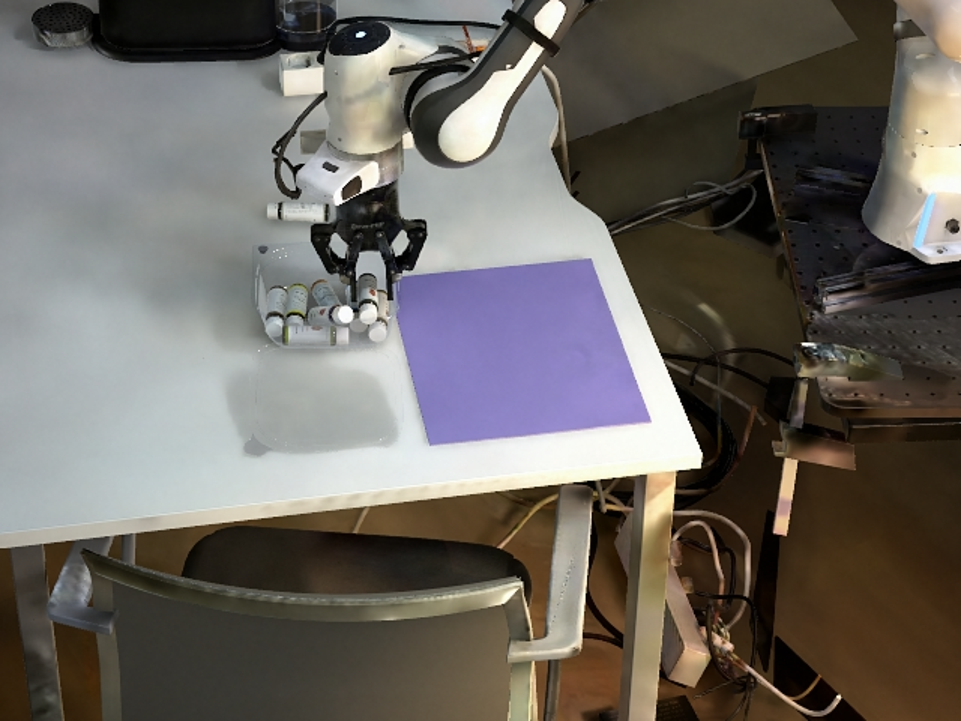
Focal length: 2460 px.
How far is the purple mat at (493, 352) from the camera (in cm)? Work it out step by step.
Real span ≈ 25.8 cm
Endpoints: (408, 362), (621, 339)
Span in pixels = √((621 − 408)² + (362 − 339)²) = 214 px
Depth = focal length × real span ÷ span in pixels = 2460 × 25.8 ÷ 214 = 296.6 cm
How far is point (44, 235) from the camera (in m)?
3.10
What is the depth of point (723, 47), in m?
4.06
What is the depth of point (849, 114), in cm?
330.0
